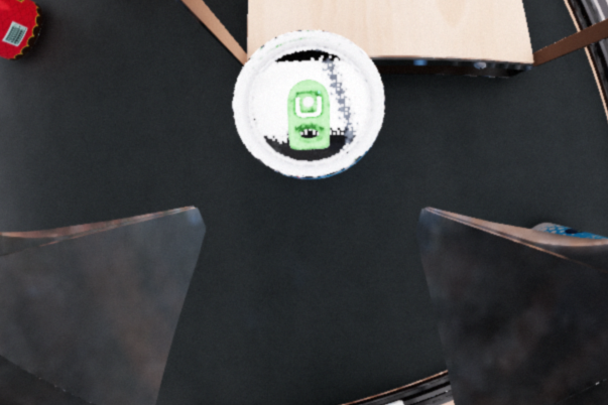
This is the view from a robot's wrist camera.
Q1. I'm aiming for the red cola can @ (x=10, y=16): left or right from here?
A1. left

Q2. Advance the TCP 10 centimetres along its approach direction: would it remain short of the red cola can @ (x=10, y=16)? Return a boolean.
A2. true

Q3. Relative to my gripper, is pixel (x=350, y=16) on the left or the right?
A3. right

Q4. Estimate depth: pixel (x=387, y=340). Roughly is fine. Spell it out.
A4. twenty-five centimetres

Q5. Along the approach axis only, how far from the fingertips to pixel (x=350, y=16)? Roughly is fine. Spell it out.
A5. fifteen centimetres

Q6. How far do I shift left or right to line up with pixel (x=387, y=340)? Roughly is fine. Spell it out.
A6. five centimetres to the right

